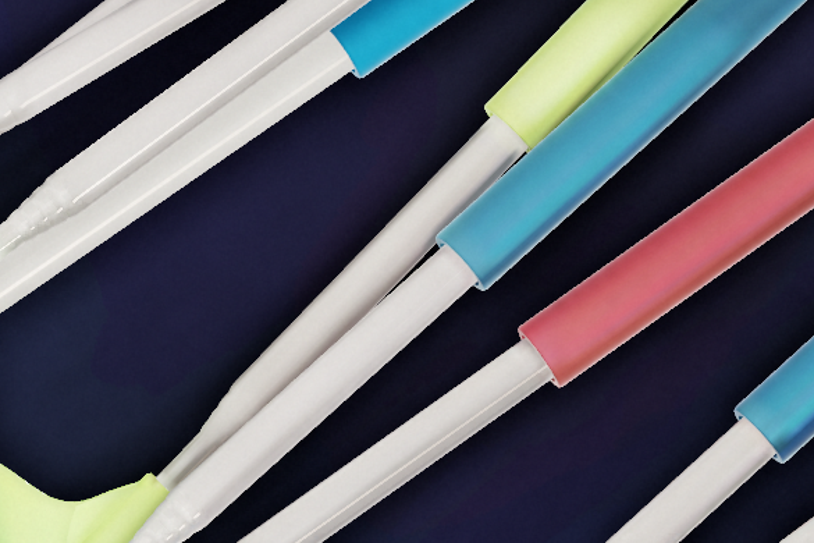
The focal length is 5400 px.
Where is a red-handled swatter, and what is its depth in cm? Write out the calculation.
Location: (750, 209)
Edges: (608, 263), (651, 323)
Apparent span = √((651 - 608)² + (323 - 263)²) = 74 px
Actual span ≈ 1.2 cm
Depth = focal length × actual span / apparent span = 5400 × 1.2 / 74 = 87.6 cm
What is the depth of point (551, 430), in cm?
88.4
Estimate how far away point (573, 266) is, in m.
0.89
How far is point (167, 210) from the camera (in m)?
0.89
